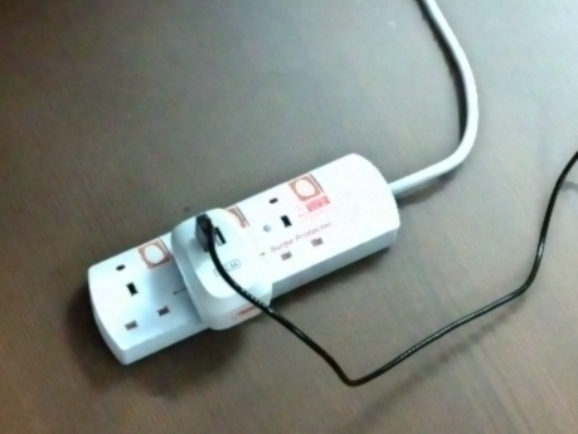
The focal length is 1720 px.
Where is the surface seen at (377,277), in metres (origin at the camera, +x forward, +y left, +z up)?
(1.116, -0.057, -0.039)

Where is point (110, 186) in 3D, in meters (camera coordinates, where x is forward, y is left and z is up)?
(1.138, 0.118, 0.020)

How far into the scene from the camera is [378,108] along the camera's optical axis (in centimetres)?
117.2

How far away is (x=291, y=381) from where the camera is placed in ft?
3.55

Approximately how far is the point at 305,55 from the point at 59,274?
231 mm

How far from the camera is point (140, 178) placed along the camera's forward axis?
114.2 cm

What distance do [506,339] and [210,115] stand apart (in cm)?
25.1

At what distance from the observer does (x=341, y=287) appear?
3.648 ft

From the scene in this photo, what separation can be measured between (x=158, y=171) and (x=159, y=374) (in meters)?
0.14

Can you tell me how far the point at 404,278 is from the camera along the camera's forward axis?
1.12m

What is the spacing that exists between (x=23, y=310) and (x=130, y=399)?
0.09m

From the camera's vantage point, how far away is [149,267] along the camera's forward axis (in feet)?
3.57

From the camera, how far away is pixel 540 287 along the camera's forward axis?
1.12 meters

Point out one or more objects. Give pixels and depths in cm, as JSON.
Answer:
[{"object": "white power strip", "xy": [299, 218], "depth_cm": 110.5}, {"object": "black usb charging cable", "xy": [221, 269], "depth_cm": 96.9}]

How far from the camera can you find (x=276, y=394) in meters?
1.08
